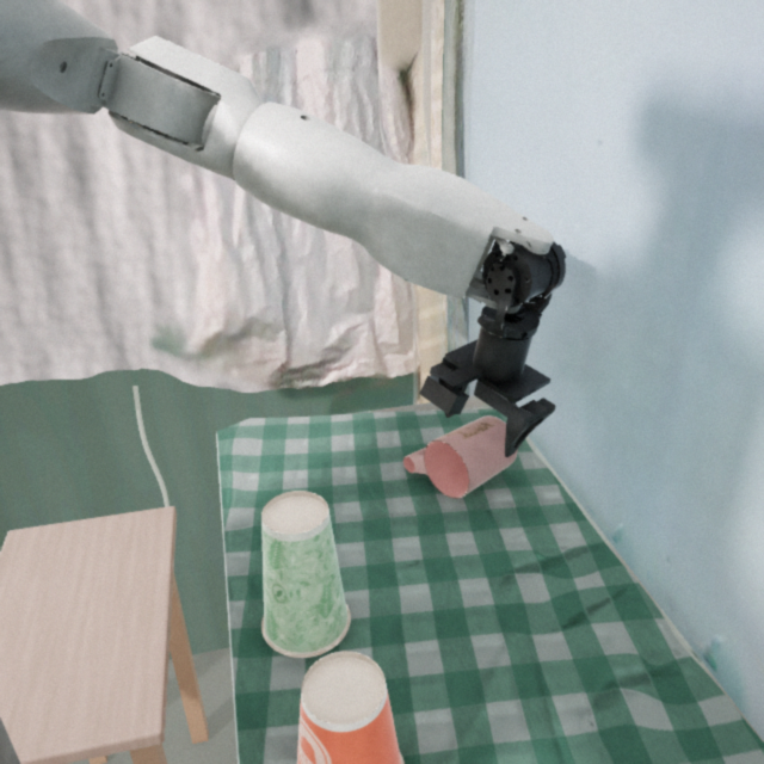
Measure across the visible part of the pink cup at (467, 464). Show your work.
Real span ≈ 7.2 cm
Endpoints: (448, 433), (479, 485)
Apparent span = √((479 − 448)² + (485 − 433)²) = 61 px
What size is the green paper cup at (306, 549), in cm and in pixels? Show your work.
Real span ≈ 15.4 cm
Endpoints: (306, 491), (306, 657)
Apparent span = 657 − 491 = 166 px
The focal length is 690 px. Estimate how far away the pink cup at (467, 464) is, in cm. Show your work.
Distance = focal length × real span / apparent span = 690 × 7.2 / 61 = 81.4 cm
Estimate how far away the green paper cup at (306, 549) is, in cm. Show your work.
Distance = focal length × real span / apparent span = 690 × 15.4 / 166 = 64.0 cm
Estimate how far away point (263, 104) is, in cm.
71.3
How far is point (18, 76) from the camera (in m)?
0.571
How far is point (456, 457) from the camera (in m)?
0.882
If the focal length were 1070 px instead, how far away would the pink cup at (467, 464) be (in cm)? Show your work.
Distance = focal length × real span / apparent span = 1070 × 7.2 / 61 = 126.3 cm
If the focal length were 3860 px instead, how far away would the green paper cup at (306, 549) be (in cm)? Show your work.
Distance = focal length × real span / apparent span = 3860 × 15.4 / 166 = 358.1 cm
